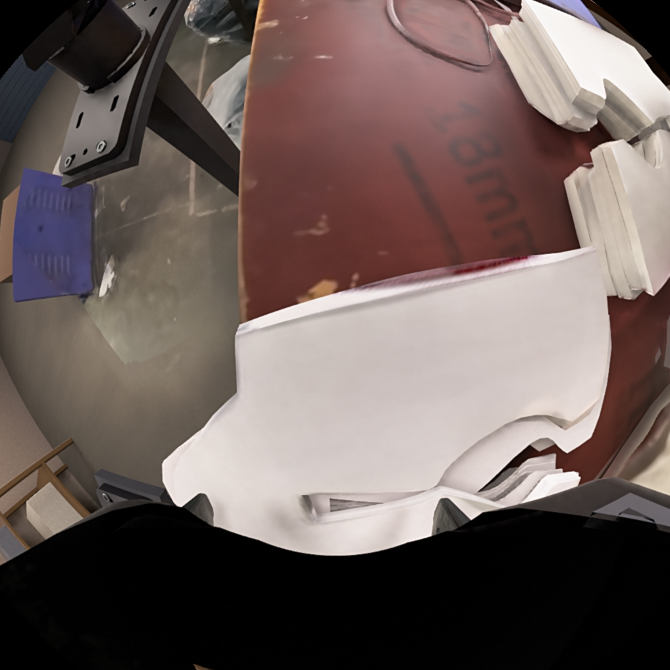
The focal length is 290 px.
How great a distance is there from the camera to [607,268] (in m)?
0.137

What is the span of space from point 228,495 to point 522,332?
16.6 cm

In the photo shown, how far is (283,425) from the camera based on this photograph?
0.399ft

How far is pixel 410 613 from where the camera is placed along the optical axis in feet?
0.035

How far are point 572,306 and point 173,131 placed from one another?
1.225ft

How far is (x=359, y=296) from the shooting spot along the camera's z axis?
114 mm

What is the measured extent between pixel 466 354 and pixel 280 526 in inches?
5.16

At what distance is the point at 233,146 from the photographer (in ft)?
1.138

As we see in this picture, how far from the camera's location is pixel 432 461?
12.4 centimetres

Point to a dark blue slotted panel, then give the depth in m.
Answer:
[68,244], 0.945 m

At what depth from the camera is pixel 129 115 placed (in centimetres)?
12.3

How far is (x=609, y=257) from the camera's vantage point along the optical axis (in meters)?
0.132

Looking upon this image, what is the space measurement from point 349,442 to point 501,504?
112 mm

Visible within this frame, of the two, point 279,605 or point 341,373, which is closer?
point 279,605

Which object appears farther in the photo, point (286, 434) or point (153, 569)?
point (286, 434)

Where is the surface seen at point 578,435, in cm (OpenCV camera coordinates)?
(15.4, 6.4, 13.1)

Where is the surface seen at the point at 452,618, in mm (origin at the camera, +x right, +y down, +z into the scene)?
(7, 17, 10)

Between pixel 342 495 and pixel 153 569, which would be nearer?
pixel 153 569
